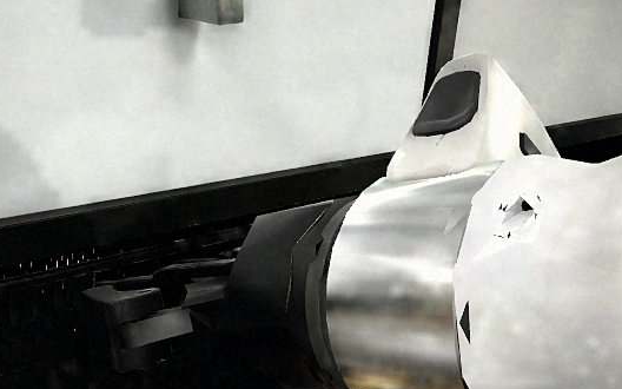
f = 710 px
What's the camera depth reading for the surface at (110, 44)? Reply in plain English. Its depth is about 10.9 inches.
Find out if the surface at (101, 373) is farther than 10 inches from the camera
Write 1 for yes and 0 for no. 1
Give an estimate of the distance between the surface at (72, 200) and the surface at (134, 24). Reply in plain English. ~2.9 inches
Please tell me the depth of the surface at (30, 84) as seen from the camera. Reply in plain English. Its depth is about 10.2 inches.
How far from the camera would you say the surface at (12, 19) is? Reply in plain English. Depth: 9.8 inches.
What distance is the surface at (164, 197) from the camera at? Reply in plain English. I'd estimate 12.2 inches.
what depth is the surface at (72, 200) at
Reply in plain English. 11.1 inches or so.
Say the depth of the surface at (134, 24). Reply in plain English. It's roughly 11.1 inches from the lens.
